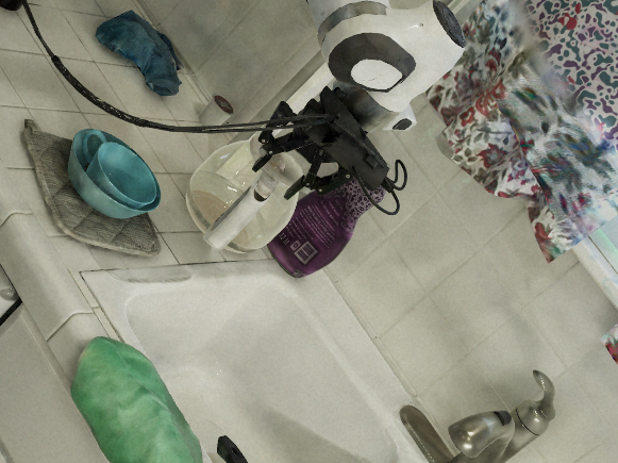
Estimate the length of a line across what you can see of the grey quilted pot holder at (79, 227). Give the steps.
True span ≈ 20.5 cm
Edges: (26, 146), (140, 255)
Apparent span = √((140 − 26)² + (255 − 146)²) = 158 px
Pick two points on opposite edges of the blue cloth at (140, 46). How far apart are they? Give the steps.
True span ≈ 15.3 cm
Edges: (110, 19), (181, 83)
Apparent span = √((181 − 110)² + (83 − 19)²) = 96 px
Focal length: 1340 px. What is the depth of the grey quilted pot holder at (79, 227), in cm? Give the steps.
Distance from the camera = focal length × true span ÷ apparent span = 1340 × 20.5 ÷ 158 = 173.9 cm
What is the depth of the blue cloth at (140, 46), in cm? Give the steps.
Distance from the camera = focal length × true span ÷ apparent span = 1340 × 15.3 ÷ 96 = 213.6 cm
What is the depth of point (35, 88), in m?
1.886
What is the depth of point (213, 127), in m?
1.570
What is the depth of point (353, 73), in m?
1.597
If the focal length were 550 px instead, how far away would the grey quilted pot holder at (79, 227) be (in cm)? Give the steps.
Distance from the camera = focal length × true span ÷ apparent span = 550 × 20.5 ÷ 158 = 71.4 cm
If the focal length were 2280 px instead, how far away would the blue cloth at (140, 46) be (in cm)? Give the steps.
Distance from the camera = focal length × true span ÷ apparent span = 2280 × 15.3 ÷ 96 = 363.4 cm
